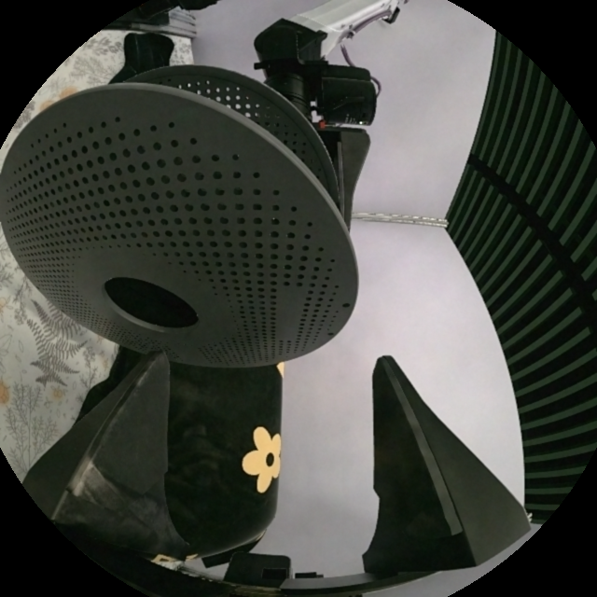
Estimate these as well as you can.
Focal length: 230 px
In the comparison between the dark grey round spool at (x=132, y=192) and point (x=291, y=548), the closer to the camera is the dark grey round spool at (x=132, y=192).
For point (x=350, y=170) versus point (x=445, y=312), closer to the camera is point (x=350, y=170).
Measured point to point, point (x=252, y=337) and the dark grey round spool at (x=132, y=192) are 3.7 inches apart.
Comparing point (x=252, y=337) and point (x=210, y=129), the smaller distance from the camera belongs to point (x=210, y=129).
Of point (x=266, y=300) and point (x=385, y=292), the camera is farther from point (x=385, y=292).
